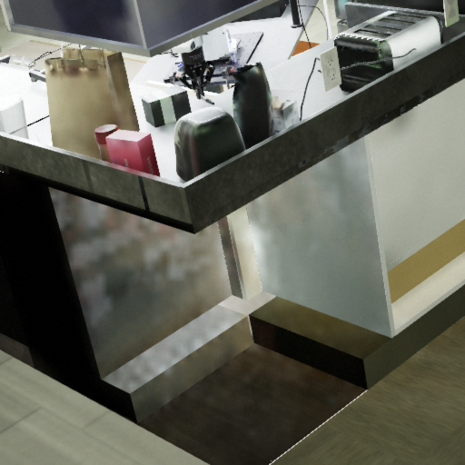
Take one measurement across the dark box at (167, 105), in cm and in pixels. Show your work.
True size ≈ 15.1 cm
Edges: (144, 113), (188, 98)
Size in the image = √((188 - 144)² + (113 - 98)²) = 46 px
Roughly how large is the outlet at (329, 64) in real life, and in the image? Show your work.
True size ≈ 11.1 cm
Edges: (327, 50), (333, 88)
Size in the image = √((333 - 327)² + (88 - 50)²) = 38 px
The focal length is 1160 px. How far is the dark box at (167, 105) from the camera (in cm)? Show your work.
Depth = focal length × true size / size in the image = 1160 × 15.1 / 46 = 380.8 cm
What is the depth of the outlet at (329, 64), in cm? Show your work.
Depth = focal length × true size / size in the image = 1160 × 11.1 / 38 = 338.8 cm
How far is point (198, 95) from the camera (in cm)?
377.7
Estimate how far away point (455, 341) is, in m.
3.864
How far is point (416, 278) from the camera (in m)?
3.921
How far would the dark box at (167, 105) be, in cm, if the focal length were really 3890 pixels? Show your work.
Depth = focal length × true size / size in the image = 3890 × 15.1 / 46 = 1276.9 cm
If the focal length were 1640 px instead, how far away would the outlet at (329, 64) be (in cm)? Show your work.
Depth = focal length × true size / size in the image = 1640 × 11.1 / 38 = 479.1 cm
